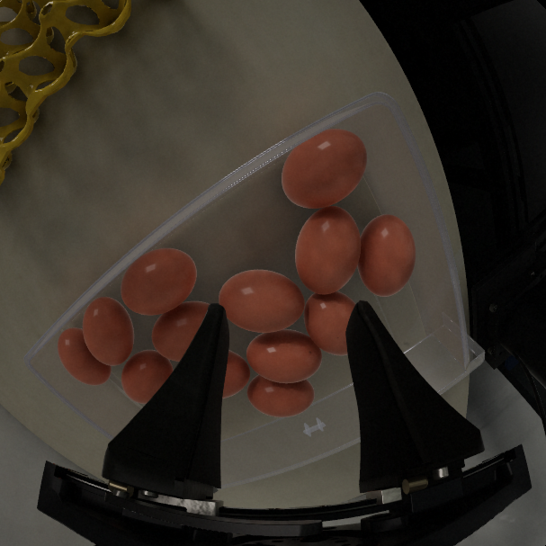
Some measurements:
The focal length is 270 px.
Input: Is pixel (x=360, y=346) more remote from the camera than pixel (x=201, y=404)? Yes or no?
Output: yes
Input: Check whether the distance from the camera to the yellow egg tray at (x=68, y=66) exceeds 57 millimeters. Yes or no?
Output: yes
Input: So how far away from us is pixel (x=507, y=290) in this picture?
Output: around 205 millimeters
